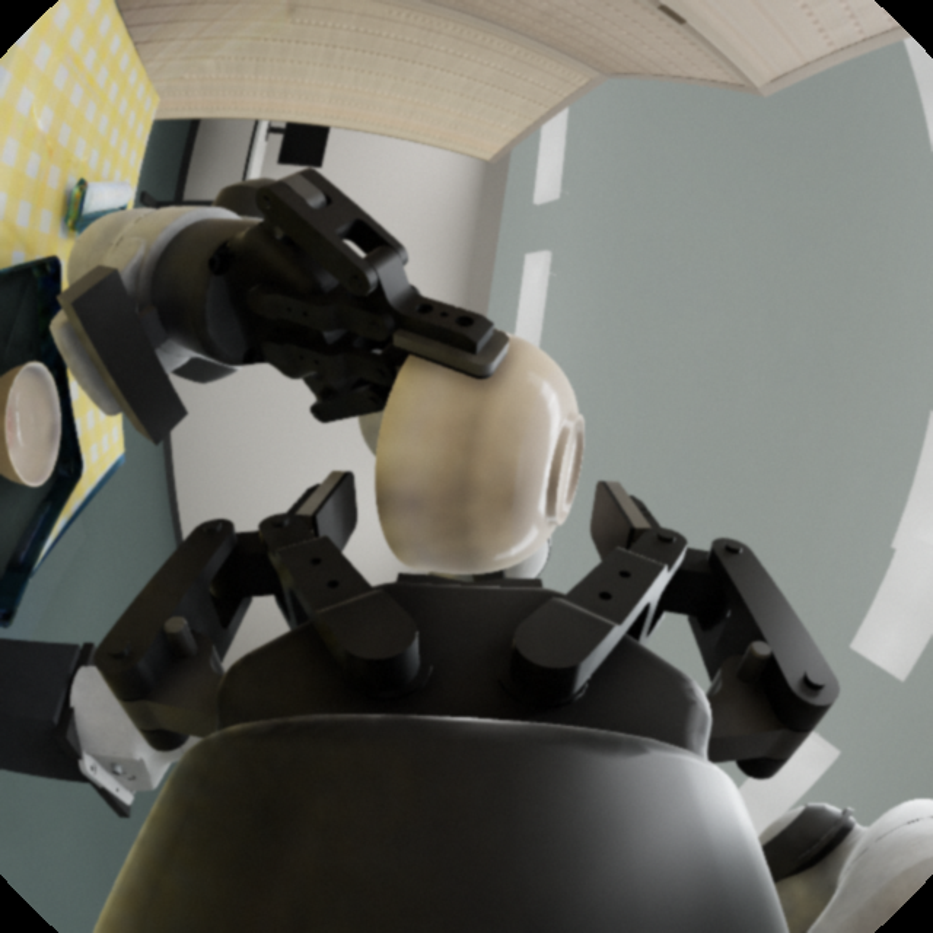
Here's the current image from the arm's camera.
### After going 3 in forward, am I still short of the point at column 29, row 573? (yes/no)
No.

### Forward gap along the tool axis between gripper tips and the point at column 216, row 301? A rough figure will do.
1 in.

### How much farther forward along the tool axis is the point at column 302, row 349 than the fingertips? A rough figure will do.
1 in.

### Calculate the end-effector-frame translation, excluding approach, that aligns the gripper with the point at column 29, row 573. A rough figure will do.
Left: 17 in / down: 5 in.

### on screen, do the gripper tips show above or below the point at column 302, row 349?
Below.

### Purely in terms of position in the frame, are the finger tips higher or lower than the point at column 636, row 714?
Higher.

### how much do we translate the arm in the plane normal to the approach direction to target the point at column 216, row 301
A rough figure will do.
Left: 5 in / up: 3 in.

